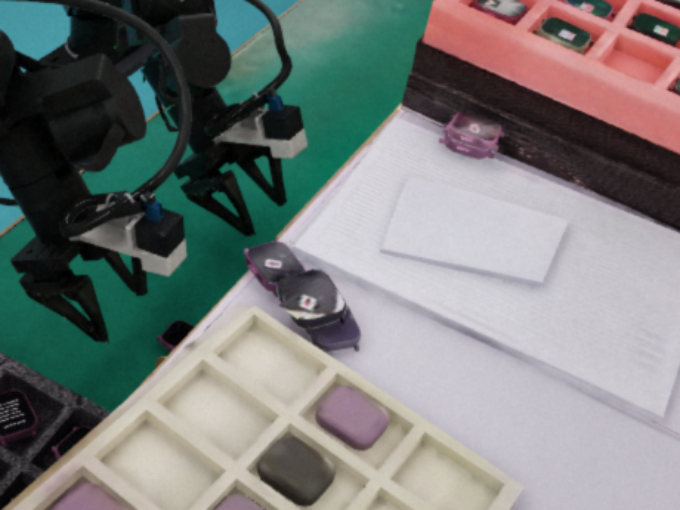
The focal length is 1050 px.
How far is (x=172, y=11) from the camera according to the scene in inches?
42.21

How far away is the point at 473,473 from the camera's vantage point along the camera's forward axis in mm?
702

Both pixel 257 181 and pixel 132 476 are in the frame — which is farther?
pixel 257 181

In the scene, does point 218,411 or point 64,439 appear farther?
point 64,439

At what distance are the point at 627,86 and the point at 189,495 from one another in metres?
0.499

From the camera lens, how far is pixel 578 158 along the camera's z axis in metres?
0.949

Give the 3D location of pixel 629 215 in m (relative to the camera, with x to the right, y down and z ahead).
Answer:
(0.254, -0.035, 0.932)

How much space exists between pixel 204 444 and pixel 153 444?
34mm

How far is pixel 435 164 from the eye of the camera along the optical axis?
0.937 metres

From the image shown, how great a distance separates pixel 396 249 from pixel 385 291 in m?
0.044

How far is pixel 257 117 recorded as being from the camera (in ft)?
3.434

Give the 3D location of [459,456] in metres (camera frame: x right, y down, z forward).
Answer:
(0.079, 0.133, 0.701)

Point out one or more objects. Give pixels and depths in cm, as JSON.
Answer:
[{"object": "white rectangular slab", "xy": [459, 218], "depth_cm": 88.0}, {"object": "dark grey rounded block", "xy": [289, 466], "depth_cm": 66.9}]

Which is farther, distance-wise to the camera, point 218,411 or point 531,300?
point 531,300

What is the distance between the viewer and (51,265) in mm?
854

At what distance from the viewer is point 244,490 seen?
0.657 metres

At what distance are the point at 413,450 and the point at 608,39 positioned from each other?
0.437m

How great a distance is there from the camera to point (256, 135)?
1.067 m
